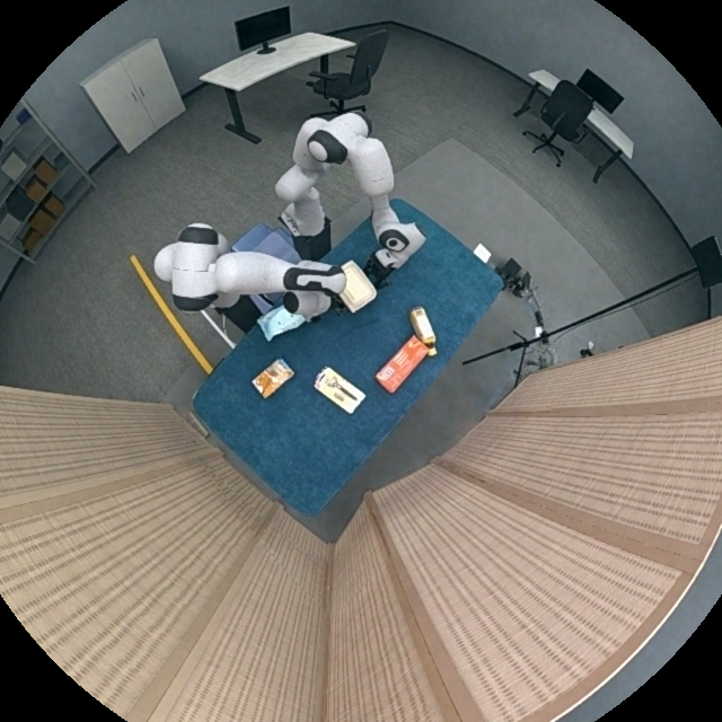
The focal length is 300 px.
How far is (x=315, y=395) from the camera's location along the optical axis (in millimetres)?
1156

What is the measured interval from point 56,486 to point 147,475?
0.47 meters

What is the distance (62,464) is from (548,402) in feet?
6.99

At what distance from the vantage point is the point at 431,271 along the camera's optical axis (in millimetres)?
1284

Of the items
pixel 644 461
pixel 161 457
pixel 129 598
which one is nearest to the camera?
pixel 129 598

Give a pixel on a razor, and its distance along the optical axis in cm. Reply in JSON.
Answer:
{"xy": [354, 396], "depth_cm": 115.4}

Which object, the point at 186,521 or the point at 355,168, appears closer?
the point at 355,168

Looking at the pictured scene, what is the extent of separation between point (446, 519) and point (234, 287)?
1.07 m

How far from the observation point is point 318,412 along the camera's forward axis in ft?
3.76

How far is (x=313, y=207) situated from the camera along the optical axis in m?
1.09

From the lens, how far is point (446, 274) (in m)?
1.29

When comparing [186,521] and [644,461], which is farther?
[186,521]

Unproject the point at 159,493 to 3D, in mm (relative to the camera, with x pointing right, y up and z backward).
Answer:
(-800, -527, -905)

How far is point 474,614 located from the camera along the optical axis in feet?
1.52

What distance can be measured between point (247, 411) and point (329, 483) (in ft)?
1.44

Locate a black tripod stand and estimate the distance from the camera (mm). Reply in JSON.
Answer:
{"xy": [526, 344], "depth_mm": 1579}

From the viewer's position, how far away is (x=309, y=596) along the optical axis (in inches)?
39.97

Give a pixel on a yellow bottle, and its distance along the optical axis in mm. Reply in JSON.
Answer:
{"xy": [424, 334], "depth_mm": 1165}

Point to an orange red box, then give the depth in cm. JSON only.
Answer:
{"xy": [394, 371], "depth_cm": 114.2}

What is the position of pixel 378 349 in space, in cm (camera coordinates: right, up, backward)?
(7.1, 4.8, -120.5)

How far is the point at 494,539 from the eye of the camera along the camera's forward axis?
0.72 metres
